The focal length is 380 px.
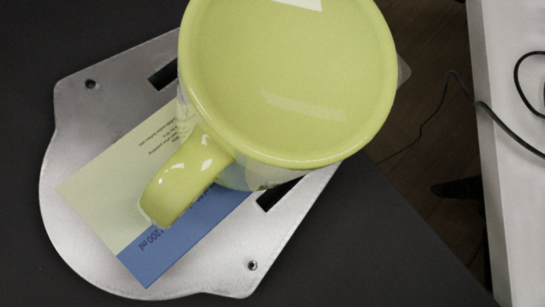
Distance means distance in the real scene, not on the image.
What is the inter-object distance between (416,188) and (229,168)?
3.693 feet

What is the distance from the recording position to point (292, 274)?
0.284m

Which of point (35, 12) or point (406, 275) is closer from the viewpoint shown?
point (35, 12)

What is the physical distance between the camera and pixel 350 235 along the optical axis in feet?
0.984

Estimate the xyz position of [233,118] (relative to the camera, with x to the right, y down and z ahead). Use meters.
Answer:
(-0.013, -0.012, 0.131)

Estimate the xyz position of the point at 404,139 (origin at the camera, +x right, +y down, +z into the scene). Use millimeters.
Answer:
(415, -44, 1201)

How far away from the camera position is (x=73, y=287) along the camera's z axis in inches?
9.78

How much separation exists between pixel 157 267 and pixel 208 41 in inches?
5.08

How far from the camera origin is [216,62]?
0.436 feet

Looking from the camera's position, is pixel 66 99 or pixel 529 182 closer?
pixel 66 99

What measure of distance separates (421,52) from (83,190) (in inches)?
50.28

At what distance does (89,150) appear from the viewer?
0.805ft

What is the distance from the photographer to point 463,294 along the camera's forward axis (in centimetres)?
31.5

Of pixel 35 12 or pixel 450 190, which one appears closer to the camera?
pixel 35 12

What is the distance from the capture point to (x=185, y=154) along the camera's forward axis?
0.137 m

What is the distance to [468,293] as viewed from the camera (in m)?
0.316

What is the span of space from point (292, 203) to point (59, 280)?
0.529 ft
